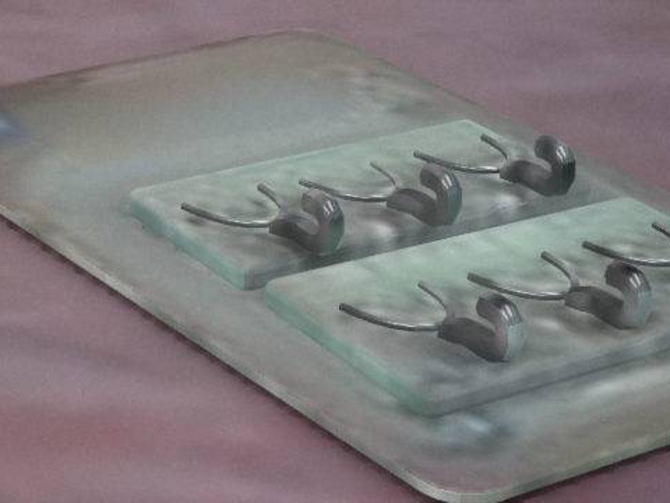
the surface at <182, 326> depth estimate ... 16.5 inches
estimated 3D distance, the surface at <90, 71> to the surface at <607, 322> ... 5.9 inches
camera-to-surface at <432, 84> distance ... 20.7 inches
the surface at <90, 71> camera depth ... 20.6 inches
the surface at <607, 322> camera depth ... 16.2 inches
